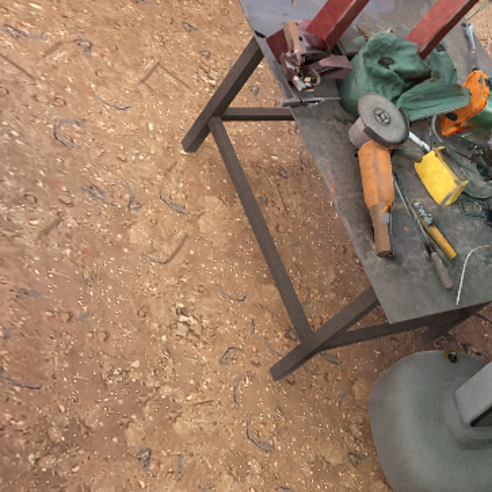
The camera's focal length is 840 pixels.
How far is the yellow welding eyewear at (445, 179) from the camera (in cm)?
264.9
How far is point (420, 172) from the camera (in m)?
2.596
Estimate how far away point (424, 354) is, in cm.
302.3
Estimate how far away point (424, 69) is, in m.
2.727
